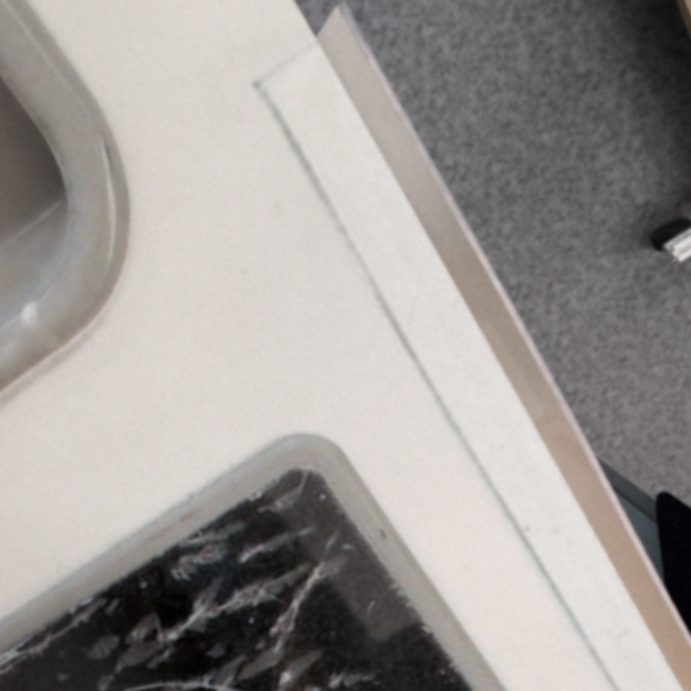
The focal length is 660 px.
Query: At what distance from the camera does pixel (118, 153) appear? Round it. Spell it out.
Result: Fifteen centimetres.
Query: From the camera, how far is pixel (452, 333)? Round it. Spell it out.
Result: Seventeen centimetres.
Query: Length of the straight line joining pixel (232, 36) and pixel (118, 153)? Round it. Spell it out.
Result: Three centimetres.
